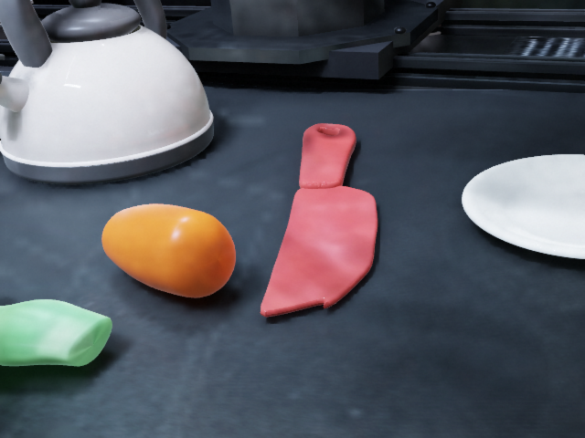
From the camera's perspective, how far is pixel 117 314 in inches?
11.03

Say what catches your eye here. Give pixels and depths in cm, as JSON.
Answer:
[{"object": "white toy kettle", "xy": [112, 122], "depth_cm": 38.8}, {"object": "toy carrot", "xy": [152, 253], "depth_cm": 27.0}]

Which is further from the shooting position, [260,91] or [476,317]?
[260,91]

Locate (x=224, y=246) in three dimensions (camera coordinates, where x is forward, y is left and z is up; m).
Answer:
(0.275, 0.025, -0.010)

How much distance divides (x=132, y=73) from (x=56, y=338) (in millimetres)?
191

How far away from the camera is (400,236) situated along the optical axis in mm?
322

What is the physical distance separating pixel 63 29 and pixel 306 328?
0.23 meters

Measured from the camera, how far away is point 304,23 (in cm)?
53.5

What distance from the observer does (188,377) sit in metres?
0.24

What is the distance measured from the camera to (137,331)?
26.9 centimetres

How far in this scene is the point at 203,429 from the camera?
0.721 ft

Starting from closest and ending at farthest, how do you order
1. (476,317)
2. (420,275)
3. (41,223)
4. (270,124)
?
(476,317)
(420,275)
(41,223)
(270,124)

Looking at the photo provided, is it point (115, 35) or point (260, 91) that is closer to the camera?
point (115, 35)

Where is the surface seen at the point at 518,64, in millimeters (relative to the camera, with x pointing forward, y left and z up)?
(494, -148, 102)

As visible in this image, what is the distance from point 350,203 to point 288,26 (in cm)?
23.4

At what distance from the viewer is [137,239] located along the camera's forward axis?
0.904 ft

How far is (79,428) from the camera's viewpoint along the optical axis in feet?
0.73

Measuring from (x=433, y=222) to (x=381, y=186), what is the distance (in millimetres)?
47
